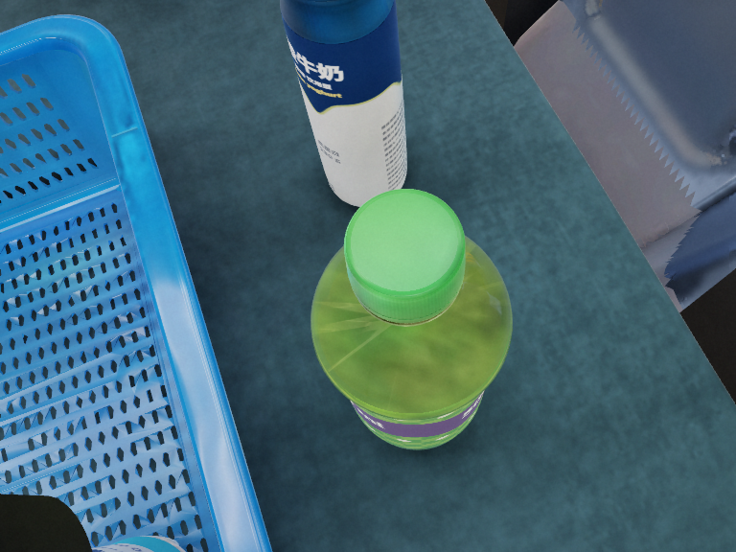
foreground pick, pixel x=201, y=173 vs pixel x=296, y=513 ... pixel x=296, y=513
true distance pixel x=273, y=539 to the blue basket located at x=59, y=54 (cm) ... 26.5
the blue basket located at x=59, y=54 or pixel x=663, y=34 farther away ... pixel x=663, y=34
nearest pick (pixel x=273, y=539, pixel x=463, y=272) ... pixel x=463, y=272
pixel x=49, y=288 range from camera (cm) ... 37.9
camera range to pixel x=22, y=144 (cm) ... 35.9
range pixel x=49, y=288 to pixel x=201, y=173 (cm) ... 11.2
